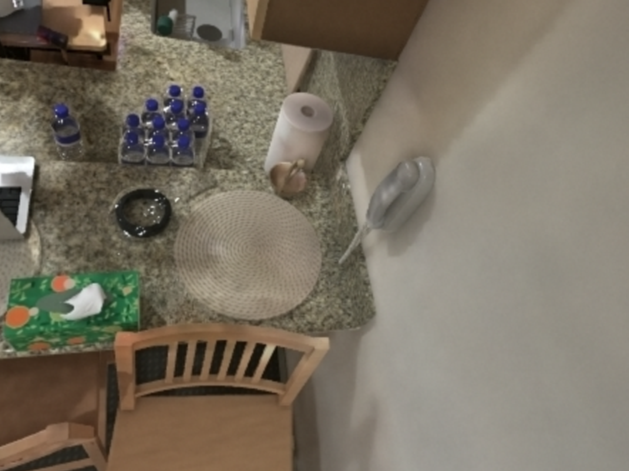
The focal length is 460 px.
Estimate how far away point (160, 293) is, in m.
1.068
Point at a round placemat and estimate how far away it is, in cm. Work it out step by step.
Location: (266, 258)
Endpoints: (204, 244), (319, 273)
Span in the image = sqrt((319 - 204)^2 + (273 - 244)^2) = 119 px
True span: about 30.5 cm
Distance = focal length * true span / span in the image = 460 * 30.5 / 119 = 117.9 cm
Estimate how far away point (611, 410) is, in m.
0.528
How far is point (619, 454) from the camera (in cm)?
51.7
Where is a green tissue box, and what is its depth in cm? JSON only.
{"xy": [36, 318], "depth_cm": 86.8}
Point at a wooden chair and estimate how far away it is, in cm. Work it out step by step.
Location: (198, 468)
Endpoints: (116, 413), (292, 430)
Span in the image = sqrt((292 - 116)^2 + (430 - 413)^2) = 177 px
True span: about 45.6 cm
Distance = focal length * true span / span in the image = 460 * 45.6 / 177 = 118.5 cm
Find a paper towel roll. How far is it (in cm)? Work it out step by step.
Location: (299, 121)
Endpoints: (274, 128), (324, 143)
Span in the image = sqrt((324 - 274)^2 + (143 - 128)^2) = 52 px
True span: about 15.0 cm
Distance = focal length * true span / span in the image = 460 * 15.0 / 52 = 132.7 cm
